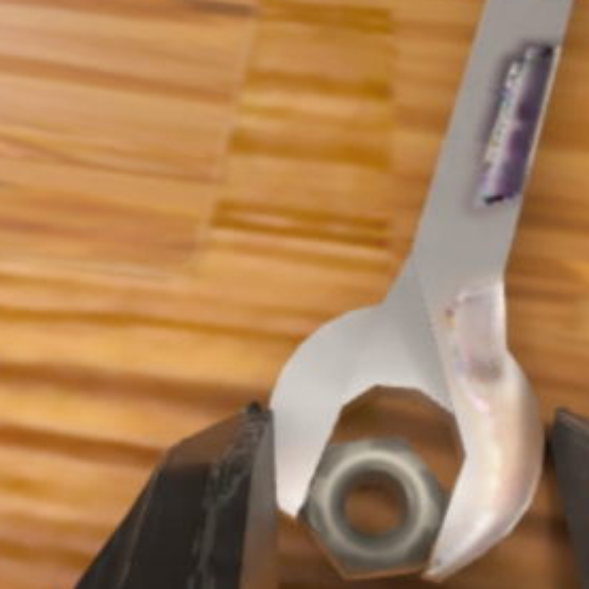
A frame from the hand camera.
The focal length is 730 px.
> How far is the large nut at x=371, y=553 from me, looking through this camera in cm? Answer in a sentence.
The camera sees the large nut at x=371, y=553 at a depth of 9.4 centimetres.
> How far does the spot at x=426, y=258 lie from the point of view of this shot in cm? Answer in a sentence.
Measured from the camera, the spot at x=426, y=258 is 11.8 centimetres away.
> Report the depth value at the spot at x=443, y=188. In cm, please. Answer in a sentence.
In this image, the depth of the spot at x=443, y=188 is roughly 12.3 centimetres.
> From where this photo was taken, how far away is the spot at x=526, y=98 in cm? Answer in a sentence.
The spot at x=526, y=98 lies at roughly 13.0 centimetres from the camera.
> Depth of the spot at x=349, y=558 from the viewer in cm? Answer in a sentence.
Along the camera's viewing axis, the spot at x=349, y=558 is 9.5 centimetres out.
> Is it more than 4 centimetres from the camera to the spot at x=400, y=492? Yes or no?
Yes
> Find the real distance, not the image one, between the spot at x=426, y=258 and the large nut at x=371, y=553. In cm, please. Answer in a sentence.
The actual distance between the spot at x=426, y=258 and the large nut at x=371, y=553 is close to 4.8 centimetres.
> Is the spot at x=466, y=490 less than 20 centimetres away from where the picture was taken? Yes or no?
Yes
